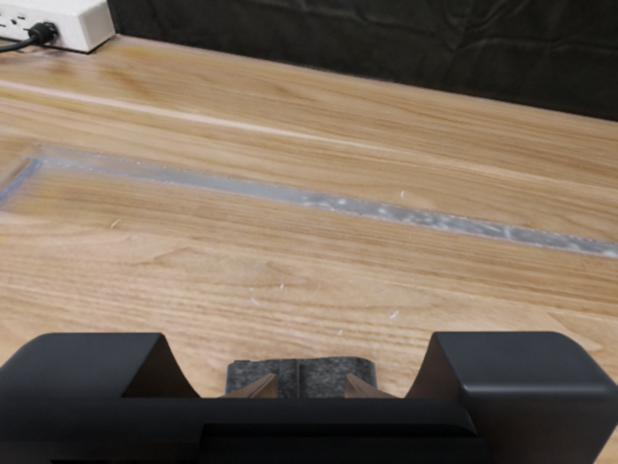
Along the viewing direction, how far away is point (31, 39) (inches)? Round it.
16 inches

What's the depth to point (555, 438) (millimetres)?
43 millimetres

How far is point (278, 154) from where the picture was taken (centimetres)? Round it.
35 centimetres

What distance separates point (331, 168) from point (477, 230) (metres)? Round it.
0.15 metres

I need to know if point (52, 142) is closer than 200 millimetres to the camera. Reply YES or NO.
NO

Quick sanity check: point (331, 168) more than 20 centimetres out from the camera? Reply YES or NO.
YES

